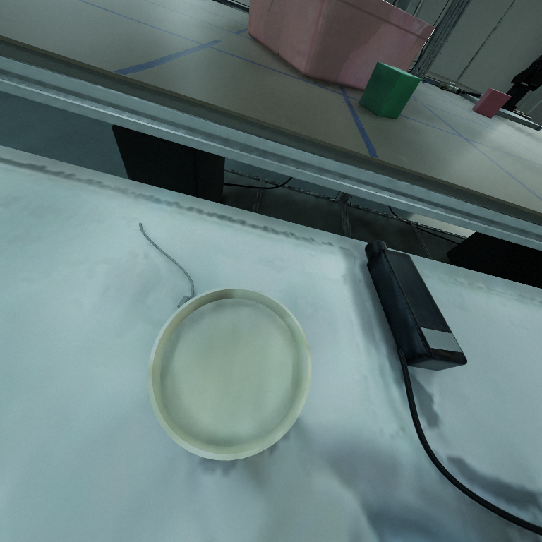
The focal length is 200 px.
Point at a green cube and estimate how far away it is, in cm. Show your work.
Pixel: (400, 84)
Endpoints: (367, 82), (407, 101)
Apparent size = √((407 - 367)² + (101 - 82)²) = 44 px
Real size ≈ 6.7 cm
Distance from the camera = focal length · real size / apparent size = 200 · 6.7 / 44 = 30.5 cm
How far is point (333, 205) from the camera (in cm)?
149.8
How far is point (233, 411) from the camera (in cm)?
6.5
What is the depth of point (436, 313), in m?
0.172
